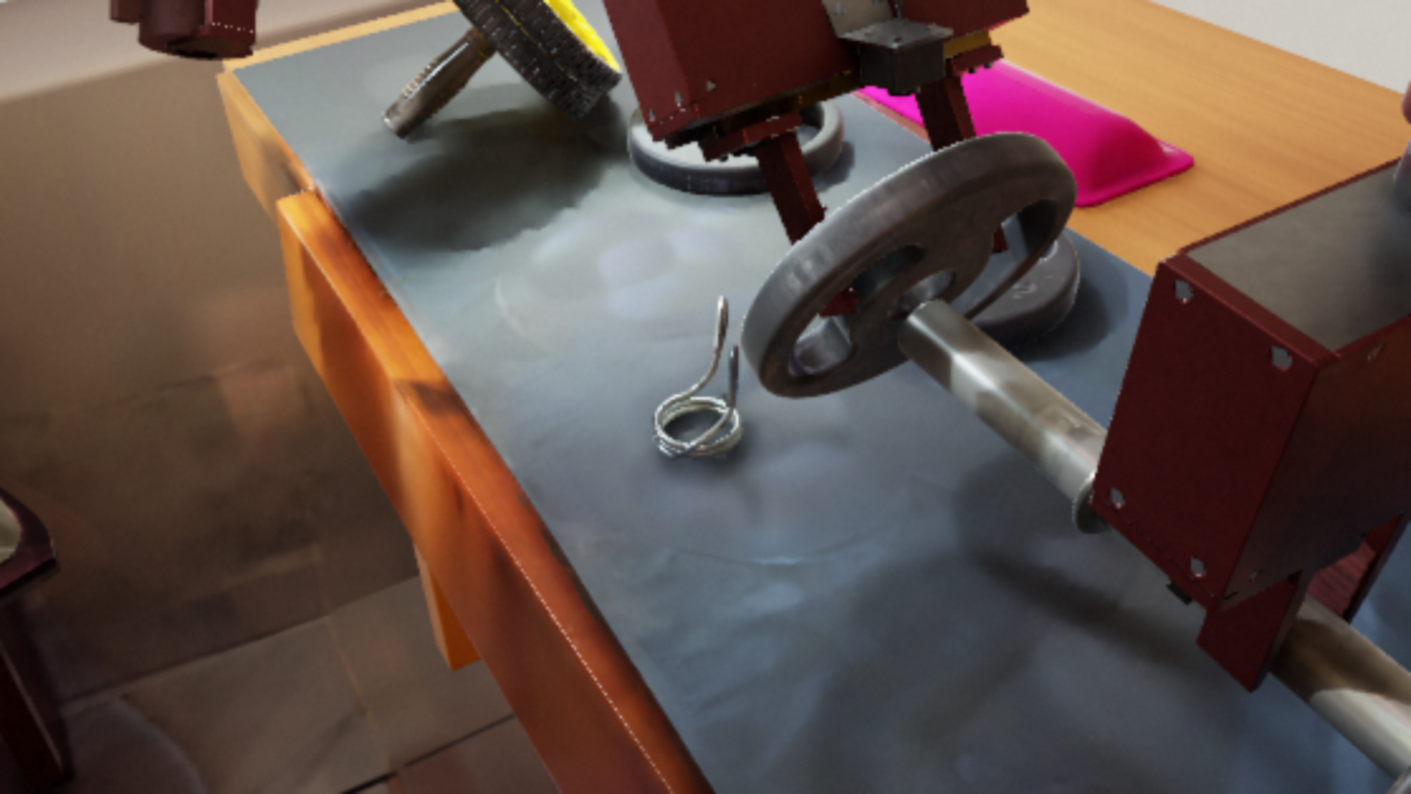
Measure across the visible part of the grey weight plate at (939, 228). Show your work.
Real span ≈ 14.1 cm
Edges: (748, 367), (1061, 159)
Apparent span = √((1061 − 748)² + (367 − 159)²) = 376 px
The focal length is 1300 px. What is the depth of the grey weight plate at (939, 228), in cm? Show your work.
Distance from the camera = focal length × real span ÷ apparent span = 1300 × 14.1 ÷ 376 = 48.8 cm
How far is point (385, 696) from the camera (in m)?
1.472
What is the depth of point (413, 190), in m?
0.875
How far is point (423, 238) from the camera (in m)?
0.821
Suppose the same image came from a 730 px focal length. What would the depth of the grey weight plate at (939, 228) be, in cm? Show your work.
Distance from the camera = focal length × real span ÷ apparent span = 730 × 14.1 ÷ 376 = 27.4 cm
